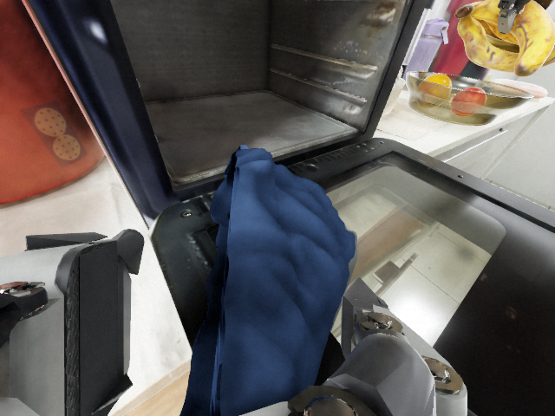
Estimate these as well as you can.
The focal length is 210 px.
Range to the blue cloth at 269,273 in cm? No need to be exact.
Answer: ~9 cm
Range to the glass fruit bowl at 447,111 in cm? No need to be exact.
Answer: ~45 cm
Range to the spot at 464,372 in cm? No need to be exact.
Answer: ~10 cm
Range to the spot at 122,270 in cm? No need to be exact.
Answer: ~8 cm
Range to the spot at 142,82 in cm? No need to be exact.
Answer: ~31 cm
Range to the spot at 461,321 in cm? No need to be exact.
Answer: ~12 cm
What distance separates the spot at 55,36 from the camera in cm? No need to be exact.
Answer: ~9 cm
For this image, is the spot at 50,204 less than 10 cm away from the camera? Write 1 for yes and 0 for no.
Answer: 0
